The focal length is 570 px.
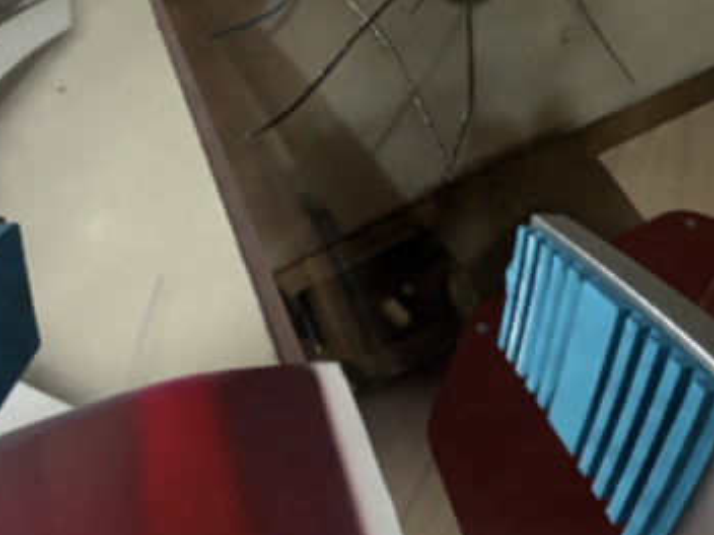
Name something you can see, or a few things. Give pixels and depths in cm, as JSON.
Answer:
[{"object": "dark box", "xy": [416, 288], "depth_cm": 90.4}]

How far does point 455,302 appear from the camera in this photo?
875 mm

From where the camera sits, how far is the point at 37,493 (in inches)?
4.22

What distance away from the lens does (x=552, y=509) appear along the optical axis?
21.52 inches

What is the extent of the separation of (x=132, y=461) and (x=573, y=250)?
0.301ft

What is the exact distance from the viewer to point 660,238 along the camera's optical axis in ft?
2.144

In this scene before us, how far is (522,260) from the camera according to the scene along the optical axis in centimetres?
8.3

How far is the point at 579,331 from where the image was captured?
6.6 cm

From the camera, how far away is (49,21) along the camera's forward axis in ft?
0.835

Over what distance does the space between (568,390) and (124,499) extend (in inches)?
3.47

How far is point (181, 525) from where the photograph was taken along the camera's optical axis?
3.86 inches

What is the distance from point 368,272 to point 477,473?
0.430m

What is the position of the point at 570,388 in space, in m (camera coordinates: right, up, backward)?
(0.027, -0.014, -0.067)

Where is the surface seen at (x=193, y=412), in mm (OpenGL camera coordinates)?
(-32, -29, -106)
